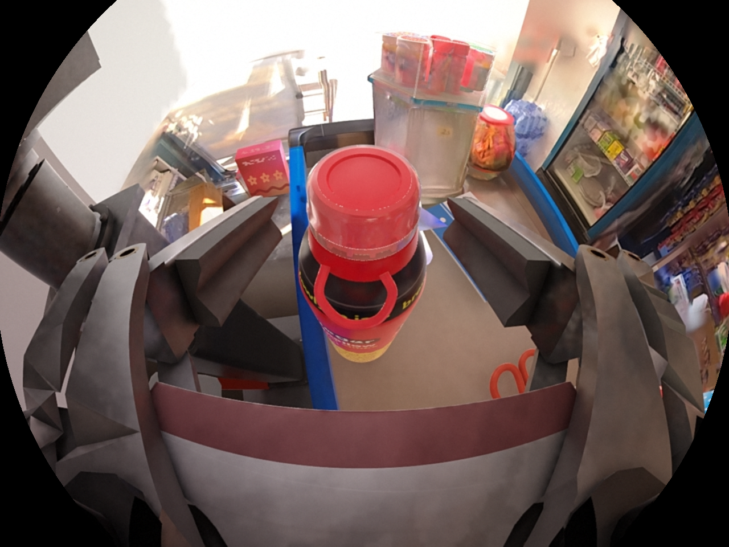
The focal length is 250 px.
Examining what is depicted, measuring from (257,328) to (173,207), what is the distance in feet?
3.48

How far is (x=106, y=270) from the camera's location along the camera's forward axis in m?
0.03

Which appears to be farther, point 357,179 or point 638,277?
point 357,179

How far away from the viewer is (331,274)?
0.394 ft

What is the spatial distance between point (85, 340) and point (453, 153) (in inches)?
18.21

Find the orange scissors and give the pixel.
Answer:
[522, 377]

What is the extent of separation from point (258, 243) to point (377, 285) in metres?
0.06

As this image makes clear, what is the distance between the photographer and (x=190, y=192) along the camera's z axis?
3.707ft

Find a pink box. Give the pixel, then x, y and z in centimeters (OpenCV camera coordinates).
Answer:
(252, 164), at (-62.0, -60.1, 121.9)

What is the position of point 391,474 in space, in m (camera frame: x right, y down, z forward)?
(0.002, 0.014, 0.014)

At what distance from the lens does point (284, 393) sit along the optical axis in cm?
94.9

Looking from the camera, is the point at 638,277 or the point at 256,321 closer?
the point at 638,277

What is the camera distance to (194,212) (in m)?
1.08

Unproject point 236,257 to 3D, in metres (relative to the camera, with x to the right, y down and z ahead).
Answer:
(-0.040, -0.005, 0.073)

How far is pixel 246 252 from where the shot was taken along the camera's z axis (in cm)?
7.9

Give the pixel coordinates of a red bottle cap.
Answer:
(380,175)

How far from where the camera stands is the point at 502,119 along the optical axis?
1.317 ft

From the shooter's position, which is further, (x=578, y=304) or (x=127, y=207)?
(x=127, y=207)

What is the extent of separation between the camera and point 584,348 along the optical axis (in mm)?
21
